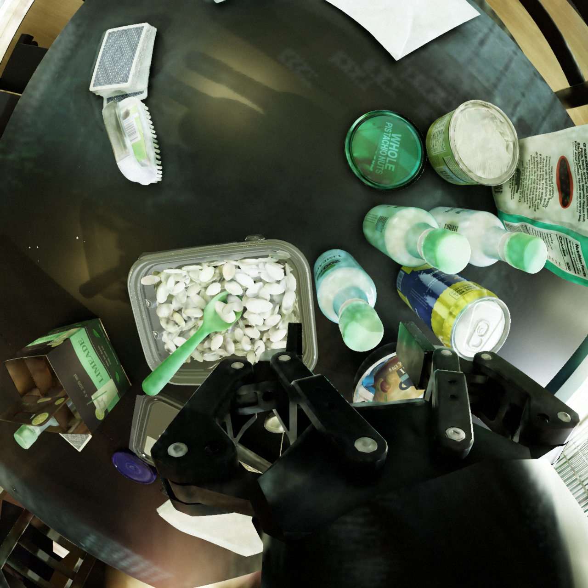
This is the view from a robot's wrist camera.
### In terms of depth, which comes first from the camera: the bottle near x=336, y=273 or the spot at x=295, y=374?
The closer one is the spot at x=295, y=374.

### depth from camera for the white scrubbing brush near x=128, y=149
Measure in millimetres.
The depth is 236 mm.

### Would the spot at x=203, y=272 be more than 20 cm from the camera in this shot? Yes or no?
yes

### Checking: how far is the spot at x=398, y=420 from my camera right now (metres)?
Looks like 0.086 m.

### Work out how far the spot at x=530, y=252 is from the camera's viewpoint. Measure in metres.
Depth: 0.156 m.

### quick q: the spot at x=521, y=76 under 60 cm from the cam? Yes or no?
yes

